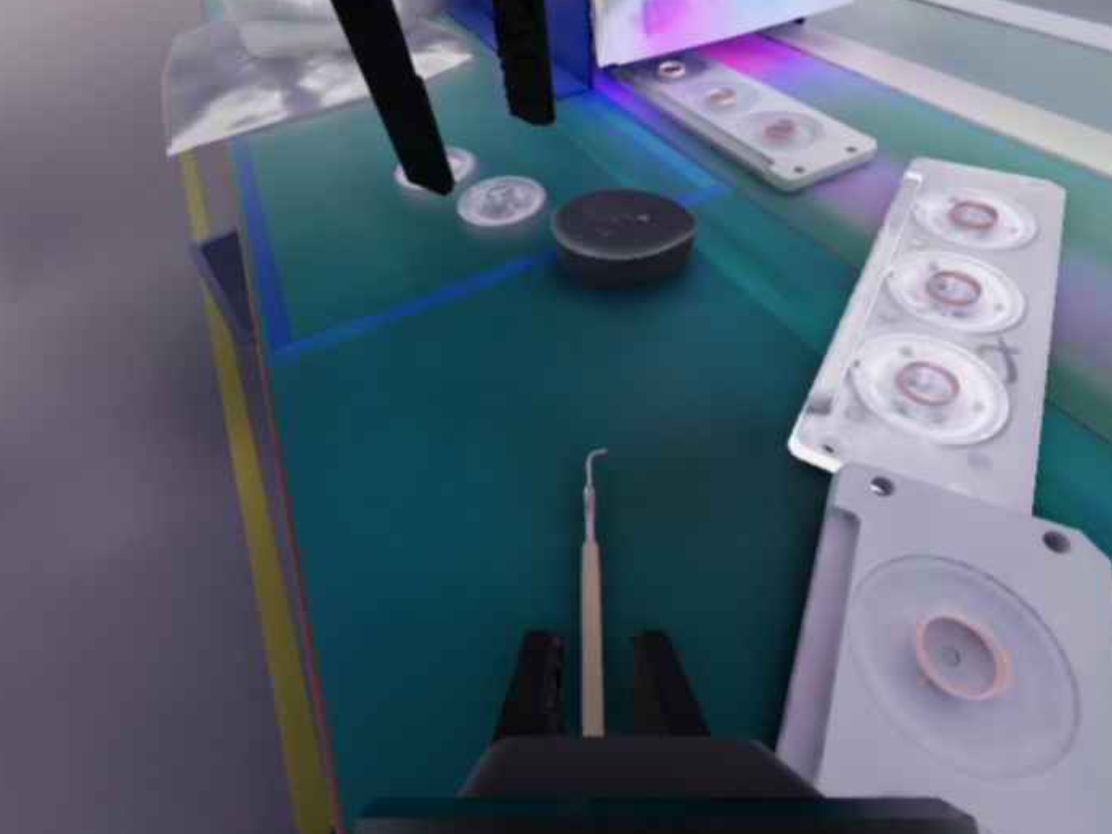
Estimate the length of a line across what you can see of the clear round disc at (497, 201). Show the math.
Real size ≈ 5.5 cm
Edges: (457, 201), (543, 201)
Size in the image = 543 − 457 = 86 px
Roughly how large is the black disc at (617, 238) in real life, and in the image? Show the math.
Real size ≈ 7.0 cm
Edges: (553, 238), (694, 238)
Size in the image = 694 − 553 = 141 px
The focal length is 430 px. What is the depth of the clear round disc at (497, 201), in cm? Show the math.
Distance = focal length × real size / size in the image = 430 × 5.5 / 86 = 27.5 cm
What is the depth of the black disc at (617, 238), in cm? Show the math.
Distance = focal length × real size / size in the image = 430 × 7.0 / 141 = 21.3 cm
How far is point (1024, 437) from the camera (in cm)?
15.3
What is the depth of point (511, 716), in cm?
8.2
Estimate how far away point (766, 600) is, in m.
0.139
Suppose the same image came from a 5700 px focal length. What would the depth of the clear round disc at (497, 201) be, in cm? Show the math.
Distance = focal length × real size / size in the image = 5700 × 5.5 / 86 = 364.5 cm
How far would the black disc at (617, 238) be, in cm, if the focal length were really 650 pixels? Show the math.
Distance = focal length × real size / size in the image = 650 × 7.0 / 141 = 32.3 cm
